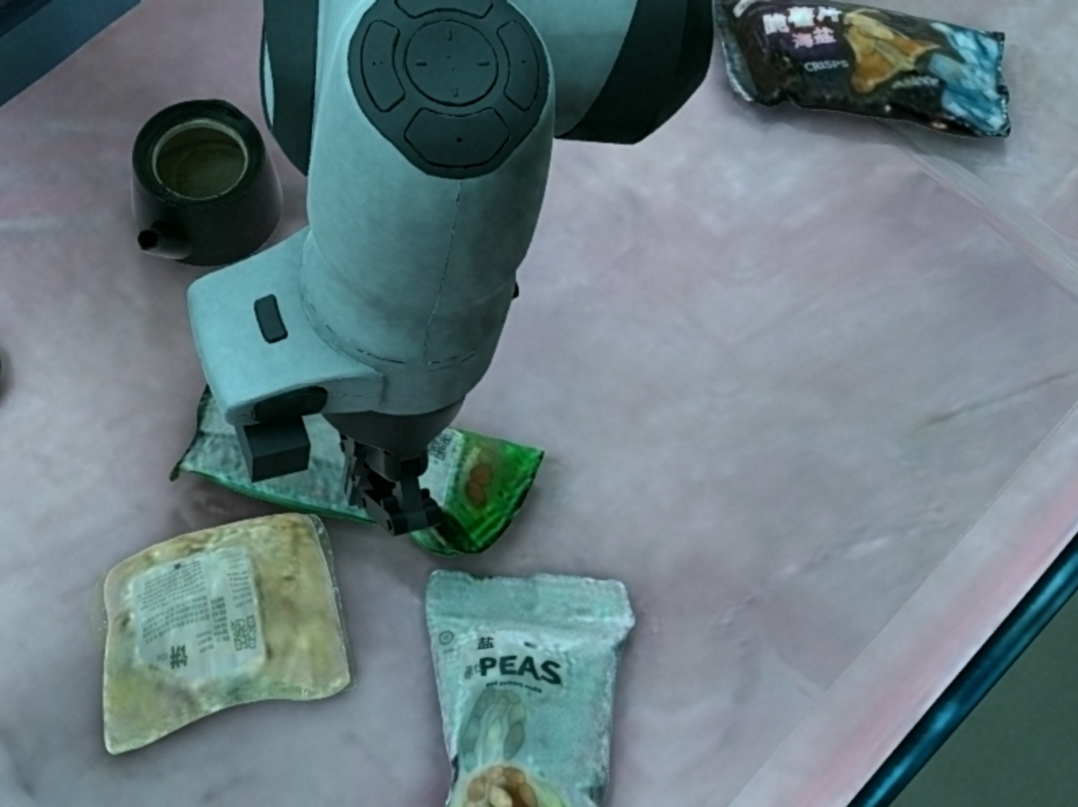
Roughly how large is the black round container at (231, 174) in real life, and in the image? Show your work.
True size ~ 10.3 cm
Edge pixels: (206, 99), (206, 266)
Size in the image = 266 - 99 = 167 px
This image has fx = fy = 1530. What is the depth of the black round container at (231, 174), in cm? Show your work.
Depth = focal length * true size / size in the image = 1530 * 10.3 / 167 = 94.4 cm
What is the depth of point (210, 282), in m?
0.64
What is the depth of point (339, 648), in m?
0.87
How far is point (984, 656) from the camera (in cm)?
91.4
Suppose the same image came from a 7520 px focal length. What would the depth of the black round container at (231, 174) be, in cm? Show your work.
Depth = focal length * true size / size in the image = 7520 * 10.3 / 167 = 463.8 cm
